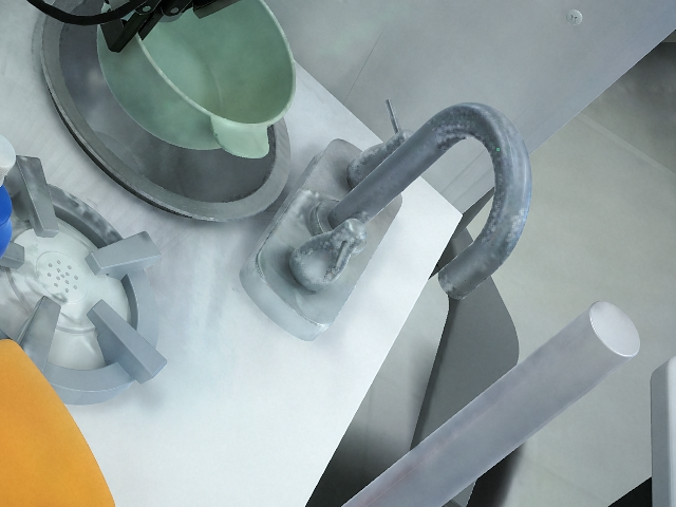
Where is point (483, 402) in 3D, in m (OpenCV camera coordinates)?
(0.056, 0.058, 1.002)

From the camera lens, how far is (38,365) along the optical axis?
4.132ft

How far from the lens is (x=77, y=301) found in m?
1.311

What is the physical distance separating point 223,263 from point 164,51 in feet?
0.438

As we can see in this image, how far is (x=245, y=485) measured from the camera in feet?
4.391

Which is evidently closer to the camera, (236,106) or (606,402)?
(236,106)

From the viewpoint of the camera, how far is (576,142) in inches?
132.02

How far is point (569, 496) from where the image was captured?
2957 millimetres

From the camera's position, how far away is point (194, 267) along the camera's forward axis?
1.408 m

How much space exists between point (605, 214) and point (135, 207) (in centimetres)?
195.3

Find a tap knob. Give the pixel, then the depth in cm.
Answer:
(307, 260), 141.8 cm

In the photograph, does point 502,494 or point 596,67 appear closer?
point 596,67

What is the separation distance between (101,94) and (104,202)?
0.471 ft

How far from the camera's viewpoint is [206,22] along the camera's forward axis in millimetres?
1490

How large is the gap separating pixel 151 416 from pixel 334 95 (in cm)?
32.5

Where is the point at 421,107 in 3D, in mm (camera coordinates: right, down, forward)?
(50, -88, 1562)

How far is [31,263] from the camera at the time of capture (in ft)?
4.287

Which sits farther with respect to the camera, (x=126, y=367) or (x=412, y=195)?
(x=412, y=195)

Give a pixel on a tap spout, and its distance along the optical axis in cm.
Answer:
[375, 195], 144.3 cm
